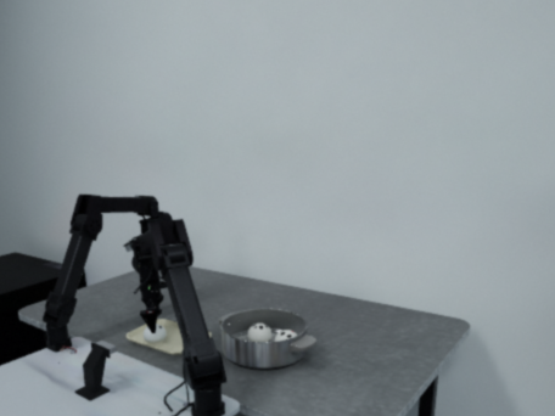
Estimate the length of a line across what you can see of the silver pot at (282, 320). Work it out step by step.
True span ≈ 23.2 cm
Edges: (221, 343), (307, 335)
Span in pixels = sqrt((307 - 221)^2 + (343 - 335)^2) = 86 px
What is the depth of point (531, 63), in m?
1.219
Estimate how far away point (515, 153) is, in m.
1.292
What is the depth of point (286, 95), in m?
1.684
